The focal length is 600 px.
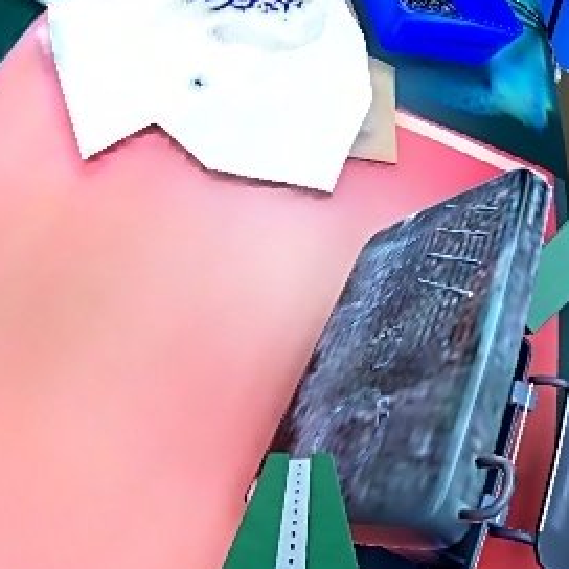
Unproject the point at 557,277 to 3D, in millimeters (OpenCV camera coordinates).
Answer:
(108, -4, 221)

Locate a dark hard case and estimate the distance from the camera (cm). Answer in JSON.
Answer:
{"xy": [413, 486], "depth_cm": 12.0}

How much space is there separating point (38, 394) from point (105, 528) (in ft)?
0.190

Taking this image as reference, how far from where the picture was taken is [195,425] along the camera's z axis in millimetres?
228

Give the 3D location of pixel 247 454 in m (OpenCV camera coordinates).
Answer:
(-0.015, 0.067, 0.227)

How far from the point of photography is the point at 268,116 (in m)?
0.288

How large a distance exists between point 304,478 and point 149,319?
0.469 ft

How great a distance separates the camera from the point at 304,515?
0.100m

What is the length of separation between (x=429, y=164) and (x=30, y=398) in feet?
0.780

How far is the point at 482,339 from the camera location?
0.442 ft

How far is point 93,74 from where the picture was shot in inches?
11.47

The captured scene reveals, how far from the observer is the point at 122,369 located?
0.231 m

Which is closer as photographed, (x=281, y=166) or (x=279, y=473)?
(x=279, y=473)

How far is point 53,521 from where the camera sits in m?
0.197

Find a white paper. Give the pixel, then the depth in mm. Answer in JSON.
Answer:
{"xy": [243, 82], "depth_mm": 285}

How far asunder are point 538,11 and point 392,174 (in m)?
0.284

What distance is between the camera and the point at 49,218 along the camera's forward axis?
0.253 meters

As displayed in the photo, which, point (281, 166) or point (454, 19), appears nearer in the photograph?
point (281, 166)
